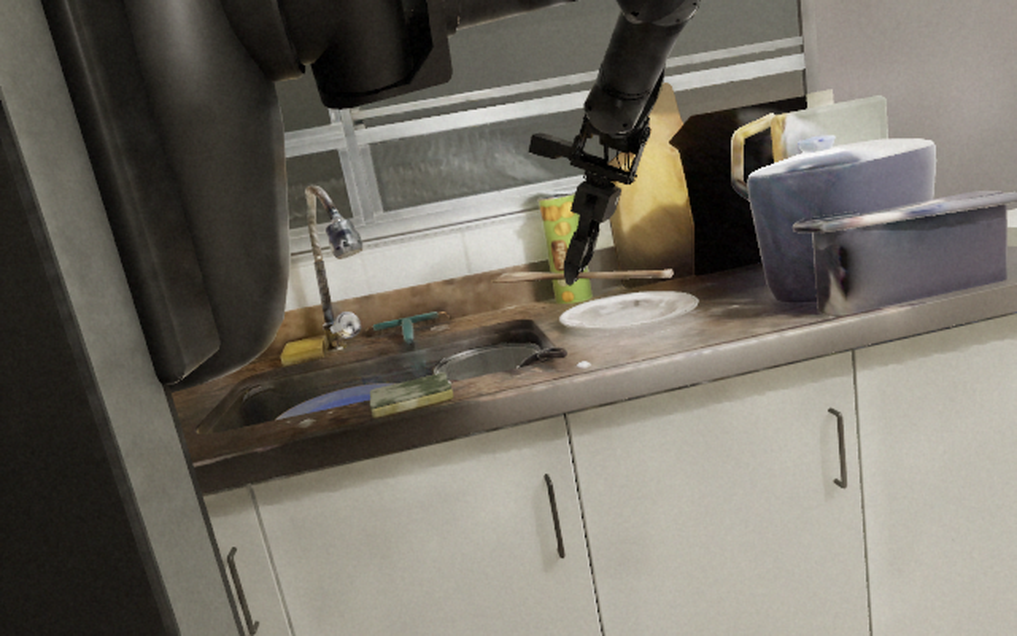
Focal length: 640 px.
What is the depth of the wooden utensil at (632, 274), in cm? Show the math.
Real size ~ 15.9 cm
Edges: (577, 276), (673, 273)
Size in pixels = sqrt((673 - 577)**2 + (276 - 273)**2) = 96 px
Depth = focal length * real size / size in pixels = 640 * 15.9 / 96 = 106.0 cm
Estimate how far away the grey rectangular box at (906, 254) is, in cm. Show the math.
Real size ~ 25.8 cm
Edges: (815, 269), (1007, 238)
Size in pixels = sqrt((1007 - 815)**2 + (269 - 238)**2) = 194 px
Depth = focal length * real size / size in pixels = 640 * 25.8 / 194 = 85.1 cm
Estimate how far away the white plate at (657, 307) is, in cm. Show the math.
Real size ~ 22.1 cm
Edges: (559, 320), (697, 302)
Size in pixels = sqrt((697 - 559)**2 + (320 - 302)**2) = 139 px
Depth = focal length * real size / size in pixels = 640 * 22.1 / 139 = 101.8 cm
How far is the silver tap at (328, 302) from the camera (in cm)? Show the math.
Real size ~ 17.4 cm
Edges: (323, 261), (336, 351)
Size in pixels = sqrt((336 - 323)**2 + (351 - 261)**2) = 91 px
Depth = focal length * real size / size in pixels = 640 * 17.4 / 91 = 122.4 cm
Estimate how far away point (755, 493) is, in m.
0.914
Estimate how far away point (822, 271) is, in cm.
88.0
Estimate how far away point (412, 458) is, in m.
0.832
